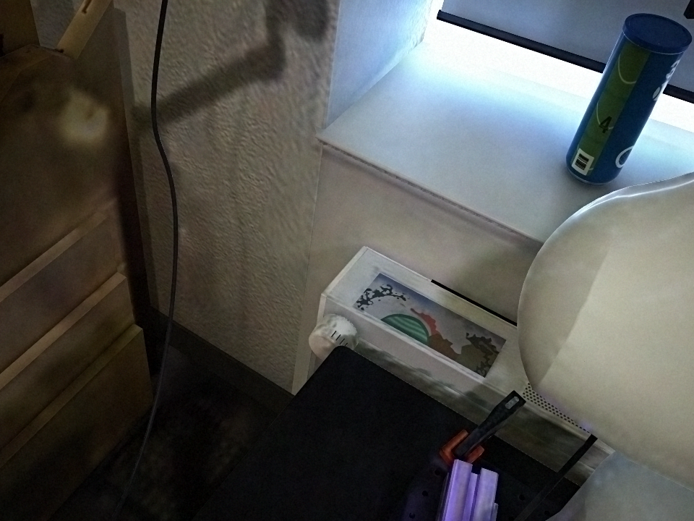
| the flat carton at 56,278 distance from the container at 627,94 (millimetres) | 857 |
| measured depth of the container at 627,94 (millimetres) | 833 |
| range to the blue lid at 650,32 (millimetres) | 803 |
